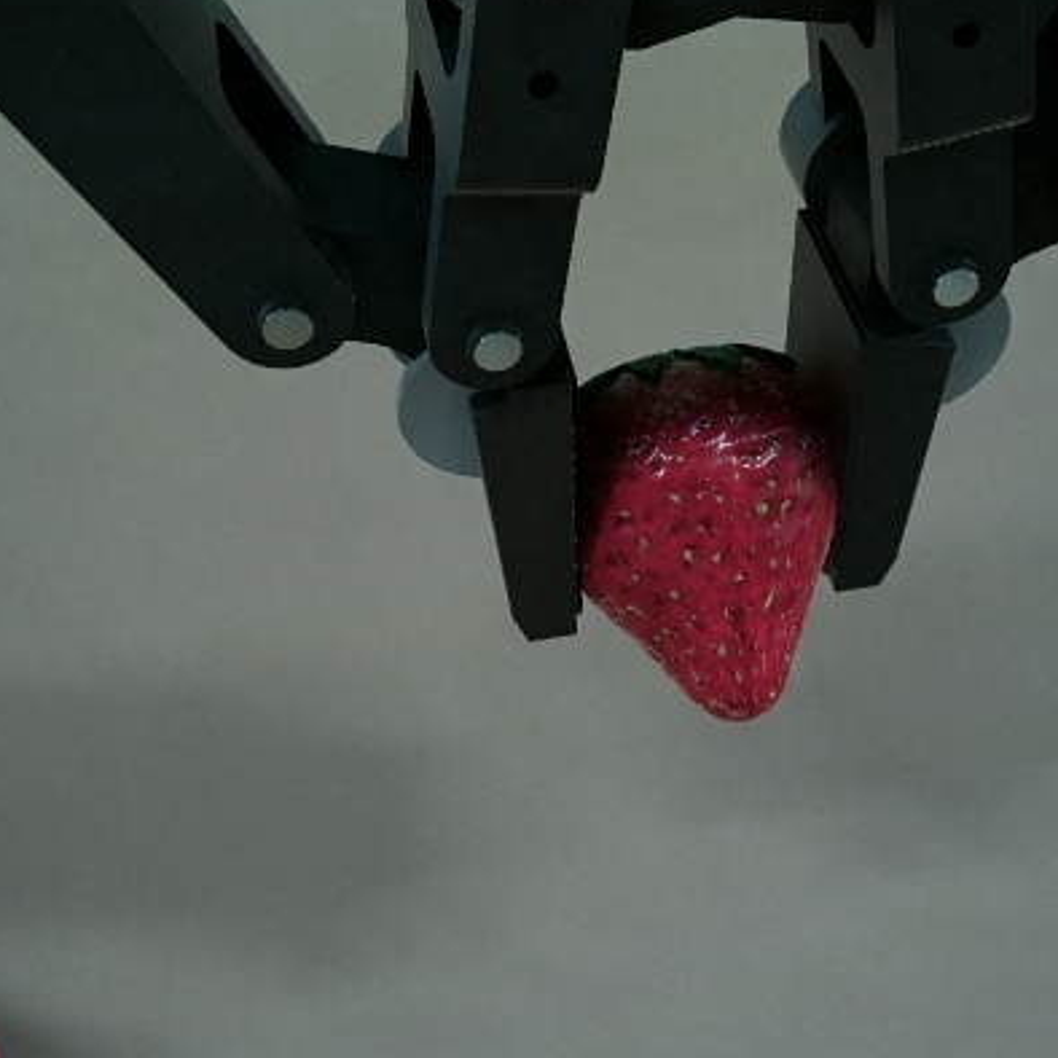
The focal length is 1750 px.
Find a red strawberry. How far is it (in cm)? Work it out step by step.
Pixel: (720, 500)
Endpoints: (704, 346), (711, 716)
Size in the image = √((711 - 704)² + (716 - 346)²) = 370 px
Real size ≈ 3.9 cm
Distance from the camera = focal length · real size / size in the image = 1750 · 3.9 / 370 = 18.4 cm
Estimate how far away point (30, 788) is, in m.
0.25
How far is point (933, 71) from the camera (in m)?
0.14
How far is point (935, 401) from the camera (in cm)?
17.8
